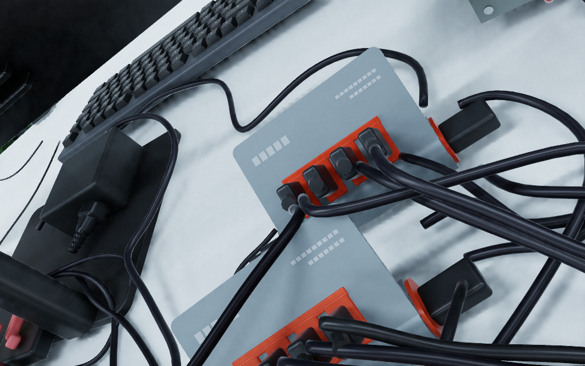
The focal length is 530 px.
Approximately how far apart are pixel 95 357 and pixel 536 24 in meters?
0.336

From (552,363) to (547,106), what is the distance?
0.111 meters

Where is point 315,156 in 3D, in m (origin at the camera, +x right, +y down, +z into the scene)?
(0.012, -0.013, 0.264)

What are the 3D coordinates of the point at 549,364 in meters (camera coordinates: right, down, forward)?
(0.088, 0.062, 0.182)

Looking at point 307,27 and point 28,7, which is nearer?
point 28,7

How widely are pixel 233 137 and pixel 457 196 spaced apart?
25.5cm

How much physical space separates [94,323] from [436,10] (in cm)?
31.6

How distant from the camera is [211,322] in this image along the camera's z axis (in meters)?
0.223

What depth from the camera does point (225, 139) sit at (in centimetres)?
42.3

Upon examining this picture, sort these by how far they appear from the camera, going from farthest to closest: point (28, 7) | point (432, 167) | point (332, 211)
point (28, 7), point (432, 167), point (332, 211)

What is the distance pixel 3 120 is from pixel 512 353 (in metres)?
0.391

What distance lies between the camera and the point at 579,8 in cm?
26.5

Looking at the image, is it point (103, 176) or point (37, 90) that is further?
point (103, 176)

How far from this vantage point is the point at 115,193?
0.441 meters

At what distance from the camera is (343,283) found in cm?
20.6

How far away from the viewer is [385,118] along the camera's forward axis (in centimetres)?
25.1

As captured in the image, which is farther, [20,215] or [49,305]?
[20,215]

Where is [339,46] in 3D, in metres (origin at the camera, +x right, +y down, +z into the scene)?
(0.035, -0.101, 0.393)

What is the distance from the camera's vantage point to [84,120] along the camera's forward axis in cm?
60.4

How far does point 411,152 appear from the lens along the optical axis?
0.248 m

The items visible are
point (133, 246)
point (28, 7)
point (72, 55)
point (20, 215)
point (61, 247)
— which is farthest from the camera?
point (20, 215)

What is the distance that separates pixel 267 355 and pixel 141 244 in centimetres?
21.0

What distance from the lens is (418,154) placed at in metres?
0.246
